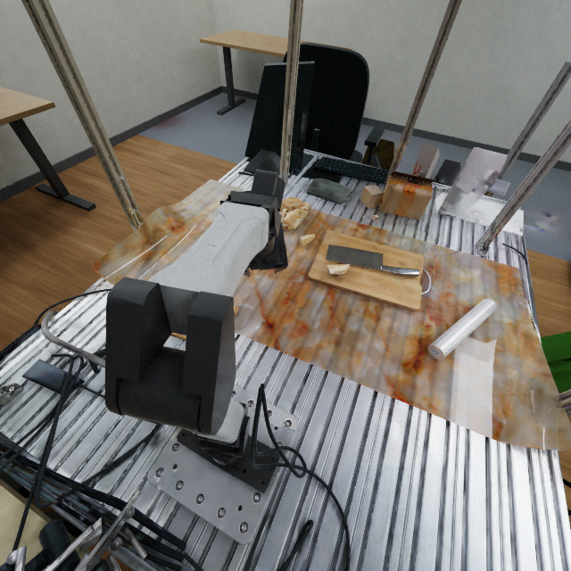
(1) closer one? the cardboard box at pixel (402, 190) / the keyboard at pixel (377, 177)
Solution: The cardboard box
(2) Length of the straight line joining the wooden cutting board at pixel (370, 285) and the cardboard box at pixel (402, 190)?
Solution: Roughly 42.0 centimeters
(3) Depth-wise, which is further back, the flat dark box at pixel (55, 383) or the wooden cutting board at pixel (370, 285)?
Solution: The wooden cutting board
(4) Now determine: point (30, 360) or the white wrapping at pixel (480, 171), which is farther from the camera?
Solution: The white wrapping at pixel (480, 171)
(5) Kindly provide the distance between point (40, 35) and the white wrapping at pixel (480, 171).
Solution: Roughly 120.7 centimeters
